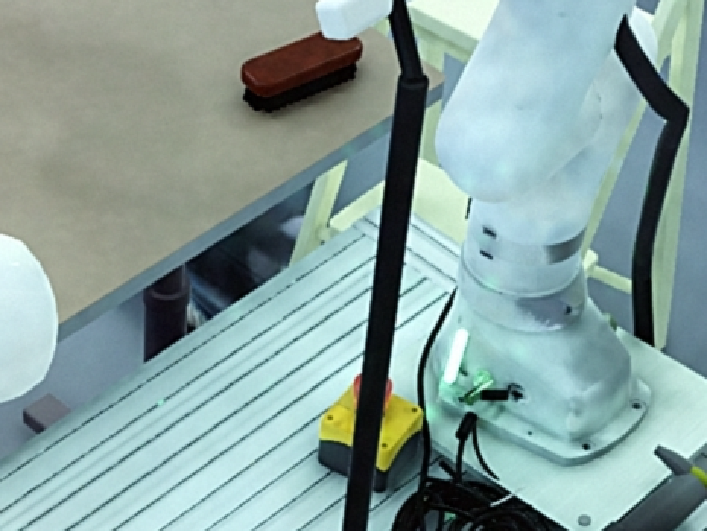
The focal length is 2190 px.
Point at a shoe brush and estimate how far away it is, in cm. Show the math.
Pixel: (283, 82)
Opposite edges: (245, 91), (363, 45)
Apparent span = sqrt((363 - 245)^2 + (91 - 45)^2) = 127 px
True span: about 13.6 cm
Depth = focal length * true span / apparent span = 2190 * 13.6 / 127 = 234.5 cm
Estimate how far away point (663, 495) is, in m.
2.076
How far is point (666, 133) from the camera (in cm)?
198.3
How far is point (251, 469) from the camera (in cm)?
213.4
